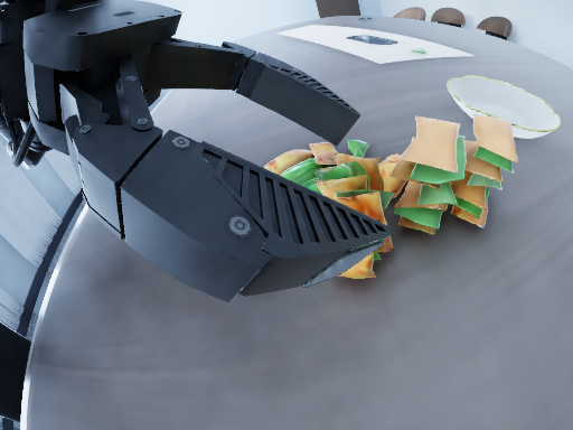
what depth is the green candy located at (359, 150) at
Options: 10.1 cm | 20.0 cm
20.0 cm
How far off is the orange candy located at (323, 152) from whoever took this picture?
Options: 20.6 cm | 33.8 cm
20.6 cm
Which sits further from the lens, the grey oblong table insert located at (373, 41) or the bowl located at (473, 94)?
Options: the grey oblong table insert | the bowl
the grey oblong table insert
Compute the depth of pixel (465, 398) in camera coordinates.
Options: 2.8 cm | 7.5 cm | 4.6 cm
7.5 cm
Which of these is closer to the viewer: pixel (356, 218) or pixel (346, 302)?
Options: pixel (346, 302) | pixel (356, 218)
pixel (356, 218)
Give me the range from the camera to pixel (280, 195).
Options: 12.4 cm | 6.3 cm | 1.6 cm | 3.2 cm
6.3 cm
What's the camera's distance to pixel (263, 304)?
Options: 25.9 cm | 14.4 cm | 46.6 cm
14.4 cm
